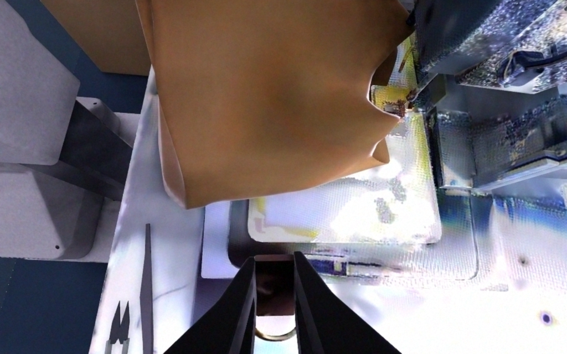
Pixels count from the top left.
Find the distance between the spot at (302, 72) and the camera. I'd estimate 25.9 cm.
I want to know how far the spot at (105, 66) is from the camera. Estimated at 122.7 cm.
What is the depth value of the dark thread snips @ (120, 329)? Somewhere near 27.2 cm.
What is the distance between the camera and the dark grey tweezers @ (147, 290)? Estimated at 28.4 cm.
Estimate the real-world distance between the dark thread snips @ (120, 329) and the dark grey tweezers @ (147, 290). Best guess: 4.1 cm.
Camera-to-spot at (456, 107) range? Roughly 35.6 cm.
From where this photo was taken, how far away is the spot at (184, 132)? I'd estimate 22.3 cm.
